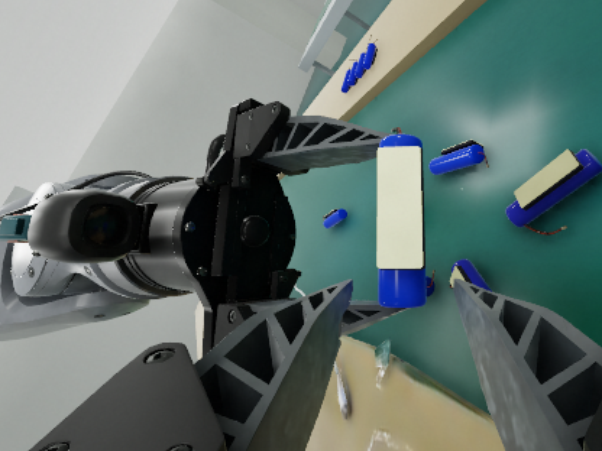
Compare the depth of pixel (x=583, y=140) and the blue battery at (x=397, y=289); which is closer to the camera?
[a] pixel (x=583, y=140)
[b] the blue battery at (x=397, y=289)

[b]

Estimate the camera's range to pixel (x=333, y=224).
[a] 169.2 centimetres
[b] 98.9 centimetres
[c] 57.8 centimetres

[c]

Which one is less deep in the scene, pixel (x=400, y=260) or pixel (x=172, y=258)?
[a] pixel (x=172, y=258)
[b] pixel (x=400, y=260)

[b]

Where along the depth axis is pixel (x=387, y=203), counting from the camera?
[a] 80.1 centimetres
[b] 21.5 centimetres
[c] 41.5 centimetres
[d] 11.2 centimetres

[d]

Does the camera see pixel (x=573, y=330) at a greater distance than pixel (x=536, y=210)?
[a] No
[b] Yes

[a]

